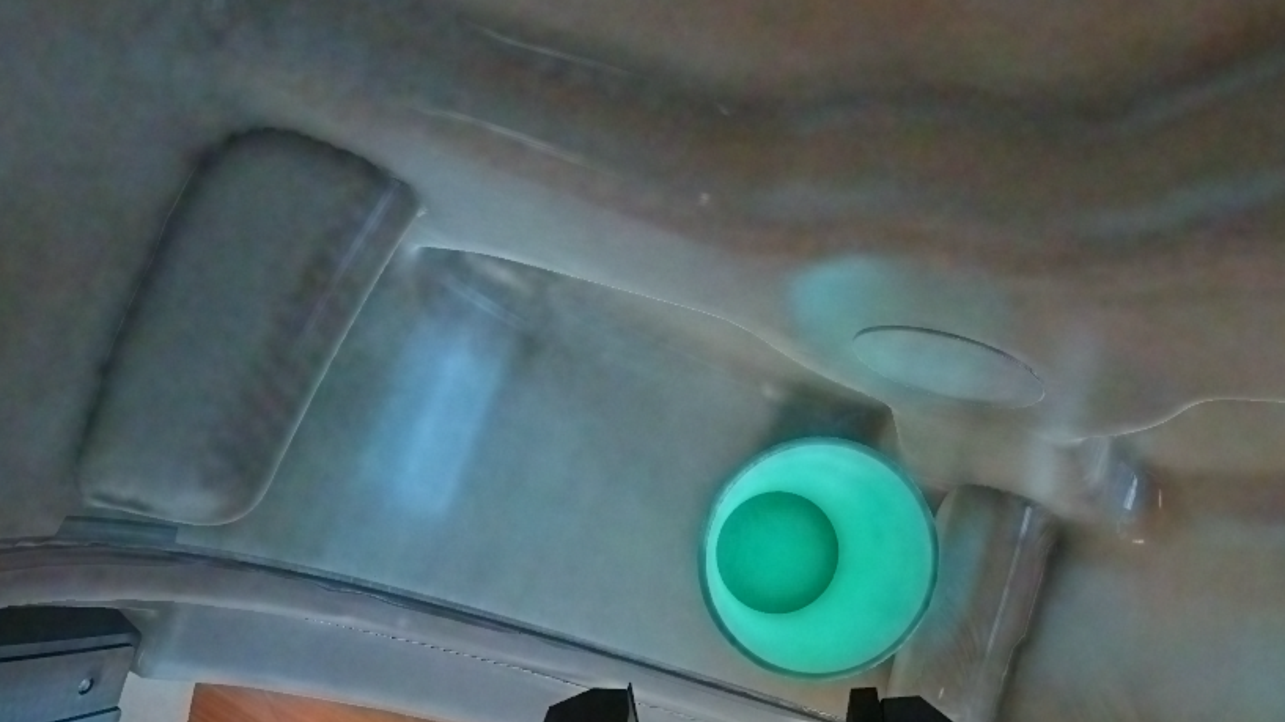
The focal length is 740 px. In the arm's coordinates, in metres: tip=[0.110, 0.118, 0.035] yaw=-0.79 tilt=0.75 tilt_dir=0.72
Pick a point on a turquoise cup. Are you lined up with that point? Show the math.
Turquoise cup: pixel (862, 576)
Going straight down, the gripper lands at: (711, 637)
Offset right in the picture ≈ 0.037 m
Offset up in the picture ≈ 0.019 m
Picture right, in the arm's axes = (cos(yaw), sin(yaw)) = (cos(-0.79), sin(-0.79)) = (0.704, -0.710)
Picture up, in the arm's axes = (-sin(yaw), cos(yaw)) = (0.710, 0.704)
Move = offset right × picture right + offset up × picture up = 0.037 × (0.704, -0.710) + 0.019 × (0.710, 0.704) = (0.040, -0.013) m
Target = tip + move = (0.110, 0.118) + (0.040, -0.013) = (0.150, 0.105) m
Length of the move = √(0.040² + (-0.013)²) = 0.042 m
Lined up (within 0.02 m)? 0.042 ≥ 0.02, so no
